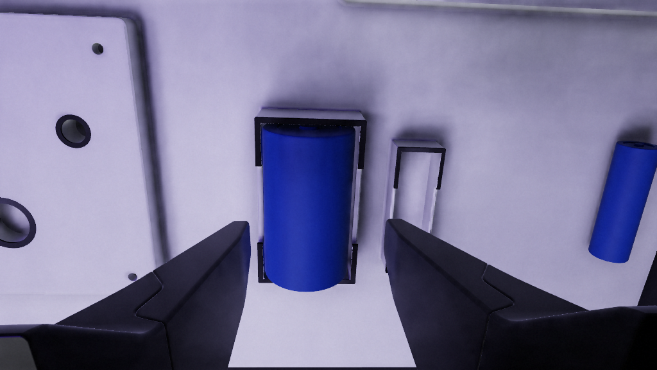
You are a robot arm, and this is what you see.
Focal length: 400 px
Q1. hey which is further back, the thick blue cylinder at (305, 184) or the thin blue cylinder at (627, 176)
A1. the thin blue cylinder

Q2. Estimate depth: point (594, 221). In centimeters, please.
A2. 17.6 cm

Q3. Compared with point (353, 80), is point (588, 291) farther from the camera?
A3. yes

